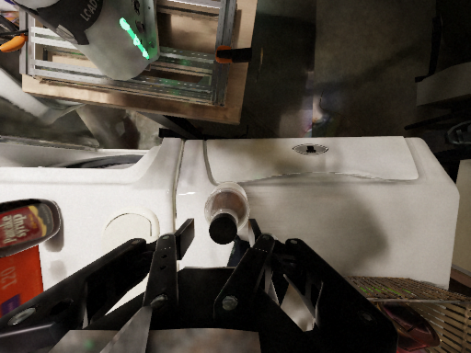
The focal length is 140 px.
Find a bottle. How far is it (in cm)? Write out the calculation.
Position in the image: (239, 205)
Endpoints: (206, 200), (249, 209)
Size in pixels = √((249 - 206)² + (209 - 200)²) = 44 px
True size ≈ 6.1 cm
Depth = focal length × true size / size in pixels = 140 × 6.1 / 44 = 19.4 cm
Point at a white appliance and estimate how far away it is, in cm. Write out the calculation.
Position in the image: (317, 153)
Endpoints: (208, 160), (412, 158)
Size in pixels = √((412 - 208)² + (160 - 158)²) = 204 px
True size ≈ 53.0 cm
Depth = focal length × true size / size in pixels = 140 × 53.0 / 204 = 36.4 cm
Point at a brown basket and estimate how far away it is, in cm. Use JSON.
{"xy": [416, 287], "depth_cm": 30.5}
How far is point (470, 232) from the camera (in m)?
0.99
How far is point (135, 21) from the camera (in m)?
0.28
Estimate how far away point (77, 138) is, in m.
0.69
